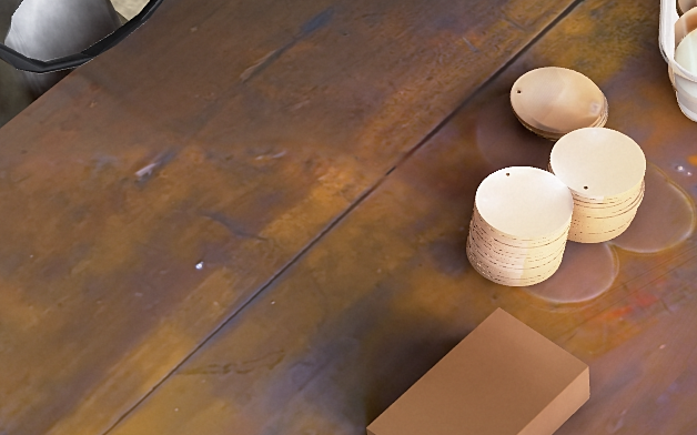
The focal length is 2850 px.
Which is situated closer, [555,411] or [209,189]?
[555,411]

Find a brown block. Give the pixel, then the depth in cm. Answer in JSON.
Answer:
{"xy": [487, 374], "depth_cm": 134.8}

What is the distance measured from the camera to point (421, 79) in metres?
1.52

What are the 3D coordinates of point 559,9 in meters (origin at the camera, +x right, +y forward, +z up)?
(0.116, 1.565, 0.114)

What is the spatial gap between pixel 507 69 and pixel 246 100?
0.14 meters

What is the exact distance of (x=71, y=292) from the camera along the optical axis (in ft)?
4.63

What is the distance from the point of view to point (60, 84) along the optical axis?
1.51 metres

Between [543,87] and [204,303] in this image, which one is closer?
[204,303]

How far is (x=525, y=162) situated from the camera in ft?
4.88

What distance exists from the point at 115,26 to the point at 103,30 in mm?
11

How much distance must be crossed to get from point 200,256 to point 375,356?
107 millimetres

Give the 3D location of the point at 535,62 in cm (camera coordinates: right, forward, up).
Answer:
(10.1, 153.6, 8.3)

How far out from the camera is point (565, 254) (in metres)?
1.44

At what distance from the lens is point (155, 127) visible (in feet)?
4.89

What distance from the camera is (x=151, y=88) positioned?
1.51 m

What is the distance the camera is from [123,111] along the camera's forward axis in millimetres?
1496

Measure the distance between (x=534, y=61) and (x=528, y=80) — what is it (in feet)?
0.09

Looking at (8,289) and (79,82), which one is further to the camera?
(79,82)
